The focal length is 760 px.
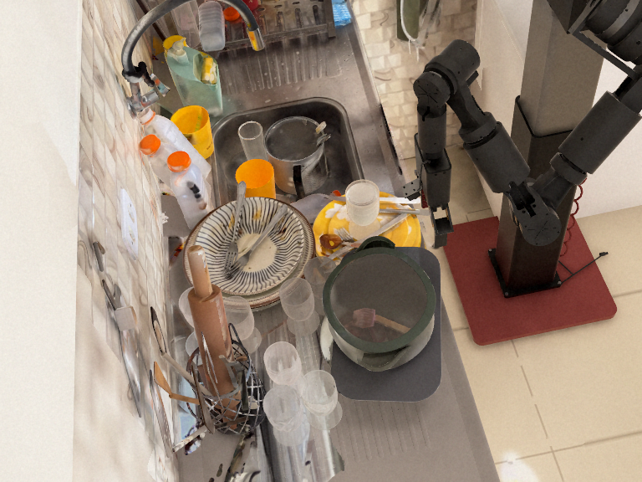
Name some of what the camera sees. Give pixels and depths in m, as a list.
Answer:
- utensil (164,426): 1.206 m
- pot (366,310): 1.345 m

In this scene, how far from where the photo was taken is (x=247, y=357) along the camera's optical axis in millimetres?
1369

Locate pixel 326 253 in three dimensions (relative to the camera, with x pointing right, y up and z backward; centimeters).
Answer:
(1.1, -2.7, -159.2)

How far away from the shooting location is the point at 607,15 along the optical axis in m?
1.170

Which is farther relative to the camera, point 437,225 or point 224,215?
point 224,215

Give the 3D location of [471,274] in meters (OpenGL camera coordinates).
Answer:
(0.507, -0.114, -2.565)

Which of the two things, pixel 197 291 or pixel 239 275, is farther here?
pixel 239 275

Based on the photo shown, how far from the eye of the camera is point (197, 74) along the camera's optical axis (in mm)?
1865

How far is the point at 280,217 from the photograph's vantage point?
161.5 cm

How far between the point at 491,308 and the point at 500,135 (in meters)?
1.361

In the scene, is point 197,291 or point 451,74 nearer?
point 451,74

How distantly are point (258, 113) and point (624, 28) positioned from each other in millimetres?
964

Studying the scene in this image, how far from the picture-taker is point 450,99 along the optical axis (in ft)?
3.970

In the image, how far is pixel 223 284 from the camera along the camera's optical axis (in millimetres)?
1555

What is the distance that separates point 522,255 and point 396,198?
0.847 metres

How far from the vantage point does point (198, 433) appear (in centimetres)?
132.2

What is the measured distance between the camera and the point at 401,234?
1.599 metres

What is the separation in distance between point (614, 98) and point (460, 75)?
27.5cm
